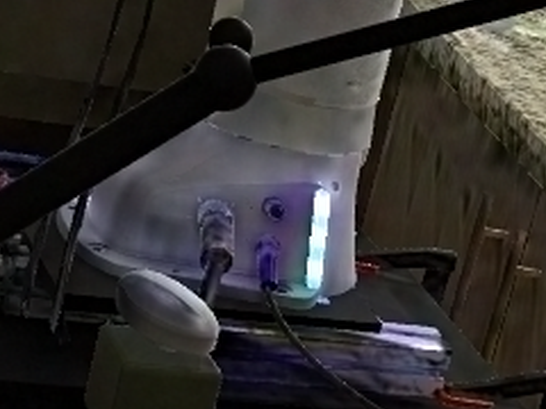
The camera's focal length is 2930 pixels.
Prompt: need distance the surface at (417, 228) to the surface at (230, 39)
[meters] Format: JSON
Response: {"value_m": 1.3}

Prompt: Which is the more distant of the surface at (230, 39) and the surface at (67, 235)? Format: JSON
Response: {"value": "surface at (67, 235)"}

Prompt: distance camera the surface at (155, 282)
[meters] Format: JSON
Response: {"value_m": 1.9}

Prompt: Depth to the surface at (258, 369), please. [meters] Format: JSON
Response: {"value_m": 2.0}

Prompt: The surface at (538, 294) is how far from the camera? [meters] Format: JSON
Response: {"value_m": 2.5}

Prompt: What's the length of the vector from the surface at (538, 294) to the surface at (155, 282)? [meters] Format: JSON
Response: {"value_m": 0.6}

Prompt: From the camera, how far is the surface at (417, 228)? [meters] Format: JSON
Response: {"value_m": 2.8}

